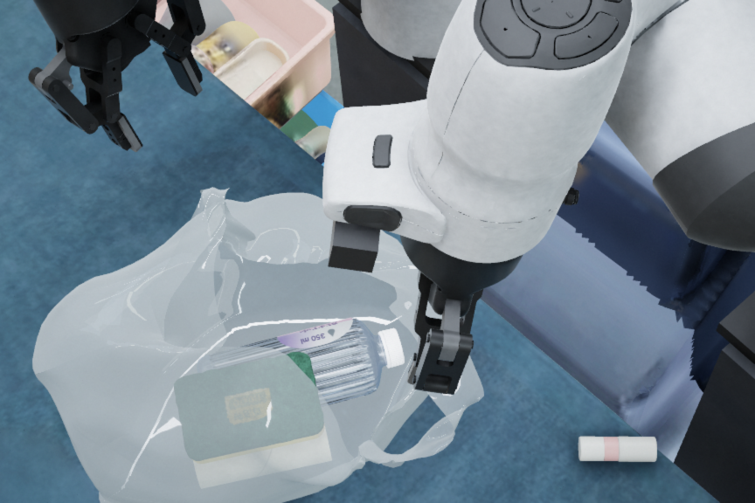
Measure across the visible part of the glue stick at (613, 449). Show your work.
Real span ≈ 6.1 cm
Edges: (578, 449), (656, 449)
Apparent span = 656 − 578 = 78 px
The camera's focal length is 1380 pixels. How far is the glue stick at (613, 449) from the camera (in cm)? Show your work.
Distance from the camera = focal length × real span ÷ apparent span = 1380 × 6.1 ÷ 78 = 107.9 cm
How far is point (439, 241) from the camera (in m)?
0.74
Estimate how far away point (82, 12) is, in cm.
90.1
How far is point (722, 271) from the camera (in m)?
1.29
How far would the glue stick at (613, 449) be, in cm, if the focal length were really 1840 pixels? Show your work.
Distance from the camera = focal length × real span ÷ apparent span = 1840 × 6.1 ÷ 78 = 143.9 cm
